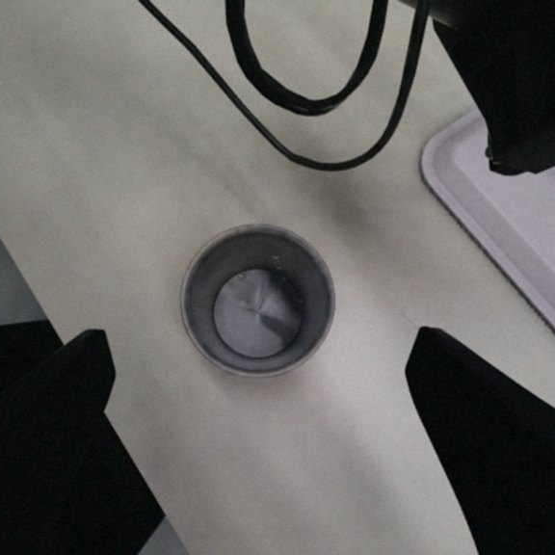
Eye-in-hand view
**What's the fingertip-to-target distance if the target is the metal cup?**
Approx. 11.1 centimeters

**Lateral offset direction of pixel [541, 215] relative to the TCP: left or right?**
Right

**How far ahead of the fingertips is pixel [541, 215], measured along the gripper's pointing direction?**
Approx. 13.2 centimeters

